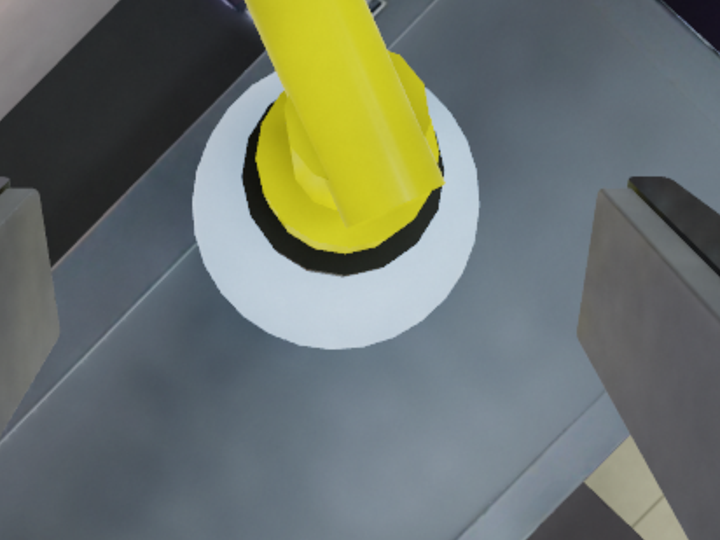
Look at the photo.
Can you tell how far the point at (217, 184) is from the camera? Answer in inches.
7.0

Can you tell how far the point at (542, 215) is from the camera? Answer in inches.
12.9

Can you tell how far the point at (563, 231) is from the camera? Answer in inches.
12.9

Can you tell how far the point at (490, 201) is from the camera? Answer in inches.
12.9

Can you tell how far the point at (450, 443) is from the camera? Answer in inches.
12.7

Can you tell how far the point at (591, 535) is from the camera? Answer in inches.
44.2

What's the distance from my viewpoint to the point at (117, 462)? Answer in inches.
12.4

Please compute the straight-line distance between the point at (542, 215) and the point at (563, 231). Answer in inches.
0.4

